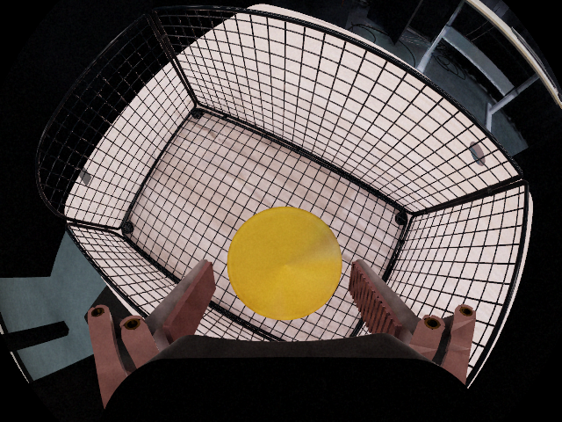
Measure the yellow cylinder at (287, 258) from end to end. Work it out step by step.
Physical size ~ 5.8 cm
Edge pixels: (244, 303), (324, 222)
Size in pixels = sqrt((324 - 244)**2 + (303 - 222)**2) = 114 px
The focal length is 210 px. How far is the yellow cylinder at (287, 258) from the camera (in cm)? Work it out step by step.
Depth = focal length * physical size / size in pixels = 210 * 5.8 / 114 = 10.7 cm
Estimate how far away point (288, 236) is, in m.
0.106
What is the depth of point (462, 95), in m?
1.050
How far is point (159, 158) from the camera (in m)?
0.235
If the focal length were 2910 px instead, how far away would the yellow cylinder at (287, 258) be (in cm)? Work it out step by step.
Depth = focal length * physical size / size in pixels = 2910 * 5.8 / 114 = 148.1 cm
